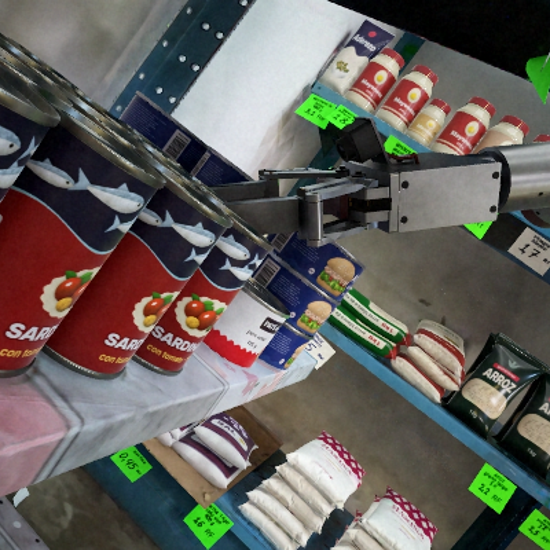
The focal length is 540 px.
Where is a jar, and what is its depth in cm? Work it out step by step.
Pixel: (367, 94)
Endpoints: (363, 69), (390, 89)
Span in the image = √((390 - 363)² + (89 - 69)²) = 34 px
Actual span ≈ 7.4 cm
Depth = focal length × actual span / span in the image = 540 × 7.4 / 34 = 117.5 cm
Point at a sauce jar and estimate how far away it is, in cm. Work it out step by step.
Pixel: (389, 113)
Endpoints: (389, 124), (429, 68)
Span in the image = √((429 - 389)² + (124 - 68)²) = 69 px
Actual span ≈ 14.4 cm
Depth = focal length × actual span / span in the image = 540 × 14.4 / 69 = 112.7 cm
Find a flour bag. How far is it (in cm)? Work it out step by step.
Pixel: (326, 451)
Endpoints: (305, 444), (353, 490)
Span in the image = √((353 - 305)² + (490 - 444)²) = 66 px
Actual span ≈ 13.0 cm
Depth = focal length × actual span / span in the image = 540 × 13.0 / 66 = 106.4 cm
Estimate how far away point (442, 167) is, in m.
0.354
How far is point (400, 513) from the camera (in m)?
1.090
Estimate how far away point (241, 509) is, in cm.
106.2
